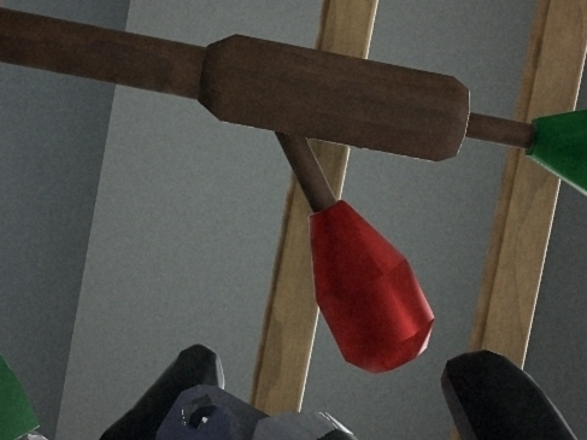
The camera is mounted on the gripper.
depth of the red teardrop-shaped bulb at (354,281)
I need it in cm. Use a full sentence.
The estimated depth of the red teardrop-shaped bulb at (354,281) from the camera is 14.6 cm.
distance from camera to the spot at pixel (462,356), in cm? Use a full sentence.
The camera is separated from the spot at pixel (462,356) by 14.8 cm.
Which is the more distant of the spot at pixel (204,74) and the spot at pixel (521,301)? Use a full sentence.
Given the spot at pixel (204,74) and the spot at pixel (521,301), the farther one from the lens is the spot at pixel (521,301).
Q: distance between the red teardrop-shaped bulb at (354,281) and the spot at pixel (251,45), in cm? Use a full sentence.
The estimated distance from the spot at pixel (251,45) to the red teardrop-shaped bulb at (354,281) is 3.8 cm.
